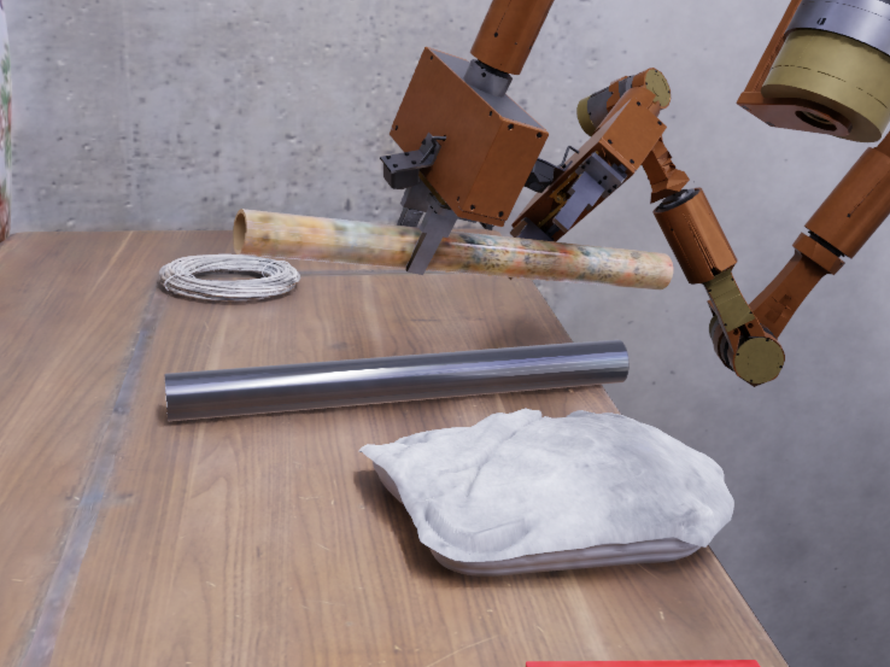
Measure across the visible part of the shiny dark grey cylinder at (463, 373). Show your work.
True span: about 44.8 cm
Endpoints: (166, 397), (629, 361)
Apparent span = sqrt((629 - 166)^2 + (397 - 361)^2) = 464 px
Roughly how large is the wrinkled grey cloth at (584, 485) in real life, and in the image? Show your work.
True span: about 25.3 cm
Endpoints: (400, 501), (723, 474)
Apparent span = sqrt((723 - 400)^2 + (501 - 474)^2) = 324 px
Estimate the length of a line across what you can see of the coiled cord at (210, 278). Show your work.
True span: about 17.6 cm
Endpoints: (159, 278), (300, 278)
Apparent span = 300 - 159 = 141 px
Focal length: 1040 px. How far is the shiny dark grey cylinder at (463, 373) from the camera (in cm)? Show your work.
Depth = focal length * true span / apparent span = 1040 * 44.8 / 464 = 100.4 cm
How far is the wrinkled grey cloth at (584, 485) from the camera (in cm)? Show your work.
Depth = focal length * true span / apparent span = 1040 * 25.3 / 324 = 81.2 cm
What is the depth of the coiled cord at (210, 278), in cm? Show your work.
Depth = focal length * true span / apparent span = 1040 * 17.6 / 141 = 129.8 cm
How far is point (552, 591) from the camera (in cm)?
71.5
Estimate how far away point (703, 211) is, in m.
1.149
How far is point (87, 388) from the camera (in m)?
1.024
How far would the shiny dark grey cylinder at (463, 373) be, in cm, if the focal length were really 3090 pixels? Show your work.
Depth = focal length * true span / apparent span = 3090 * 44.8 / 464 = 298.3 cm
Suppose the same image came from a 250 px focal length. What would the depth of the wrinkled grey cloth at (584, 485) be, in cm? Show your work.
Depth = focal length * true span / apparent span = 250 * 25.3 / 324 = 19.5 cm
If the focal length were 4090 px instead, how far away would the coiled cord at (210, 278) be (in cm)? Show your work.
Depth = focal length * true span / apparent span = 4090 * 17.6 / 141 = 510.5 cm
